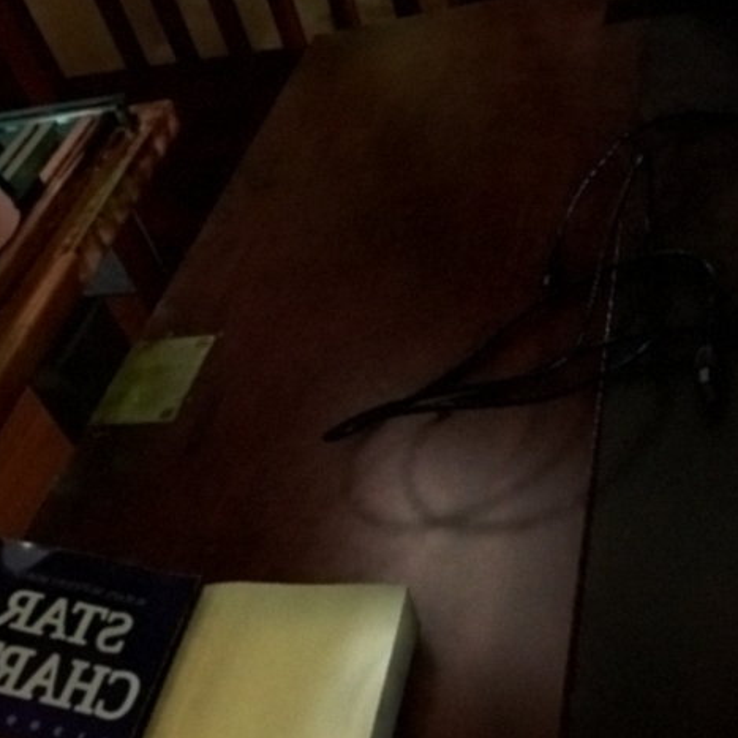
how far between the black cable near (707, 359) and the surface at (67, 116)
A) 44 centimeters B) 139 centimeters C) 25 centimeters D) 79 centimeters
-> D)
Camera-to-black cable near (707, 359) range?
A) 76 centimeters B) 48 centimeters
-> B)
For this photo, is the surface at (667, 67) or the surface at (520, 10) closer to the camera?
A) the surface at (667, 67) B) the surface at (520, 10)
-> A)
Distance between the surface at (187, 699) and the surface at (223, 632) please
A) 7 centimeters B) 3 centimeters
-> B)
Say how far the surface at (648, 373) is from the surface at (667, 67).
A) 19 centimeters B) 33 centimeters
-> B)
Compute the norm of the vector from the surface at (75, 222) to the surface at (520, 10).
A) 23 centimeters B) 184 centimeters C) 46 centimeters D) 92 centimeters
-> C)
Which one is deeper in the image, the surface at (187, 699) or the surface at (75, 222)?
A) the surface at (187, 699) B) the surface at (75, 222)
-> B)
